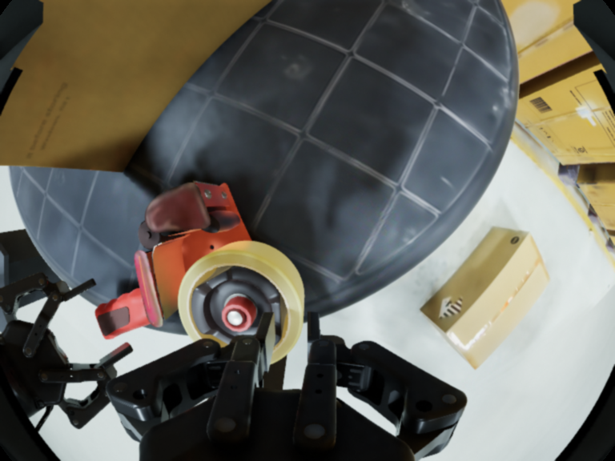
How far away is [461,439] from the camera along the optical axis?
107.7 cm

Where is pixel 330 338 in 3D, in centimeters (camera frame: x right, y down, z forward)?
(1.2, 5.6, 12.6)

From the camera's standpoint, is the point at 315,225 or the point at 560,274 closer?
the point at 315,225

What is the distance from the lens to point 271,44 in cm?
21.3

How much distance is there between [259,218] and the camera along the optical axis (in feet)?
0.76

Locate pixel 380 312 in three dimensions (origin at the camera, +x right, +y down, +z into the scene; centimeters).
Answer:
(29.1, 32.6, 96.5)

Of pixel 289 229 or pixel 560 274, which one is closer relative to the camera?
pixel 289 229

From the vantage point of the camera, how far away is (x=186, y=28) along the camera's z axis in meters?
0.15

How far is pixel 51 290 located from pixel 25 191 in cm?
26.2

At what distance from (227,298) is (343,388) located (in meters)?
1.07

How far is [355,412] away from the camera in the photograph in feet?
0.23

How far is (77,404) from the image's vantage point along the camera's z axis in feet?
0.42

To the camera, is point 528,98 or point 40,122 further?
point 528,98

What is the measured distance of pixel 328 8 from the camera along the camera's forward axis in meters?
0.21

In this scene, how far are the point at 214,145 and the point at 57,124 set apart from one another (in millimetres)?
145

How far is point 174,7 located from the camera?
125 mm

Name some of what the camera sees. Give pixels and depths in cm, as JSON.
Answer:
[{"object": "red tape dispenser", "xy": [206, 223], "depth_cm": 16.7}, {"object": "taped brown box", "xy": [512, 283], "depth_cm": 72.1}]

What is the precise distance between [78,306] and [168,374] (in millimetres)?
1528
